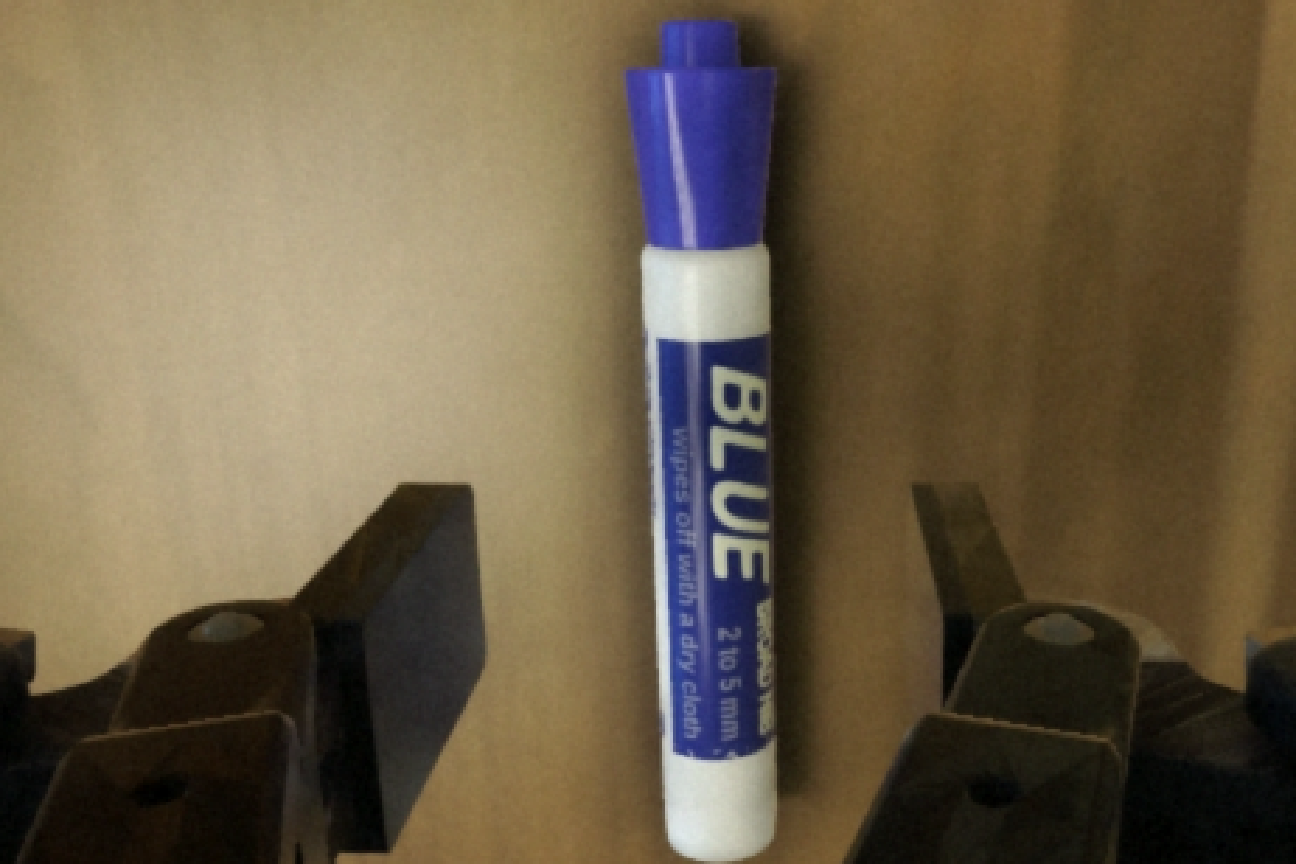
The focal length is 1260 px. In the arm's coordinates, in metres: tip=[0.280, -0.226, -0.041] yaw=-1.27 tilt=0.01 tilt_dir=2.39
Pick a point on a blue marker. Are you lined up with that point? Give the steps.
Blue marker: pixel (708, 590)
Going straight down, the gripper lands at: (713, 477)
Offset right in the picture ≈ -0.001 m
Offset up in the picture ≈ -0.016 m
Picture right, in the arm's axes = (cos(yaw), sin(yaw)) = (cos(-1.27), sin(-1.27)) = (0.296, -0.955)
Picture up, in the arm's axes = (-sin(yaw), cos(yaw)) = (0.955, 0.296)
Move = offset right · picture right + offset up · picture up = -0.001 · (0.296, -0.955) + (-0.016) · (0.955, 0.296) = (-0.016, -0.004) m
New position = tip + move = (0.280, -0.226) + (-0.016, -0.004) = (0.264, -0.230) m
Length of the move = √((-0.016)² + (-0.004)²) = 0.016 m
Lined up (within 0.02 m)? 0.016 < 0.02, so yes
